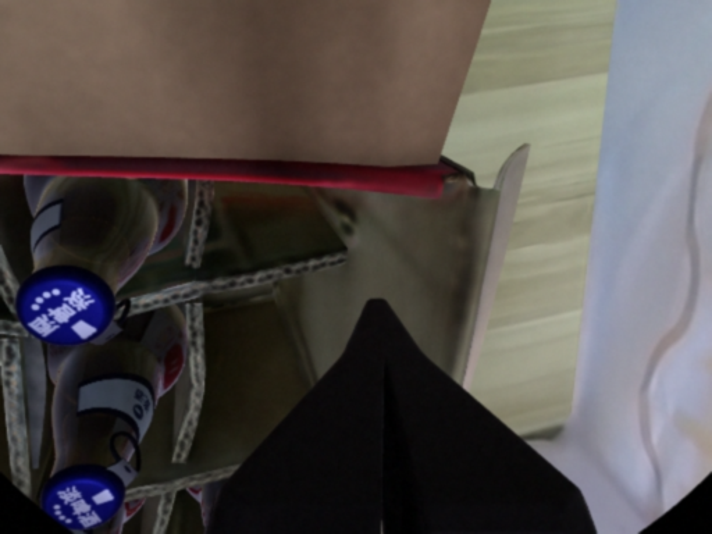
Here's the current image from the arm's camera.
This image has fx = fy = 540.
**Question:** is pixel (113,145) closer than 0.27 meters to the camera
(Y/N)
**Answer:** Y.

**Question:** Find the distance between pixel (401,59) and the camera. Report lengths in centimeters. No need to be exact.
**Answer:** About 12 centimeters.

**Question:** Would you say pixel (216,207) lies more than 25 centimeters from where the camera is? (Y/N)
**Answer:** Y.

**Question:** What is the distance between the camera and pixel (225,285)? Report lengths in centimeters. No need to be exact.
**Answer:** About 23 centimeters.

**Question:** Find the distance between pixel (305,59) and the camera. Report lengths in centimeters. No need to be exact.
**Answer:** About 11 centimeters.

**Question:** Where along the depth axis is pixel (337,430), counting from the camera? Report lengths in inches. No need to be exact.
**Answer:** About 3 inches.

